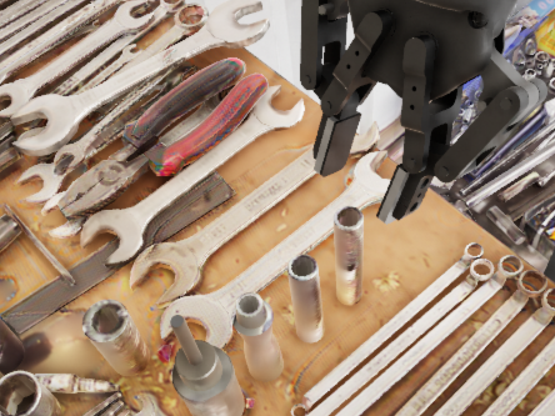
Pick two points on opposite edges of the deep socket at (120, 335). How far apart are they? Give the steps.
Physical size ≈ 2.8 cm
Edges: (100, 351), (135, 324)
Apparent size = √((135 - 100)² + (351 - 324)²) = 44 px
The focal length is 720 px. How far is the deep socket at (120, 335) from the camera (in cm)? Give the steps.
Depth = focal length × physical size / apparent size = 720 × 2.8 / 44 = 45.8 cm
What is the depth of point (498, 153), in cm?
181.8
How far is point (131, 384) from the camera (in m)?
0.500
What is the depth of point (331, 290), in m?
0.514
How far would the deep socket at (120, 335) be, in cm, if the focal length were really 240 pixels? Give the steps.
Depth = focal length × physical size / apparent size = 240 × 2.8 / 44 = 15.3 cm
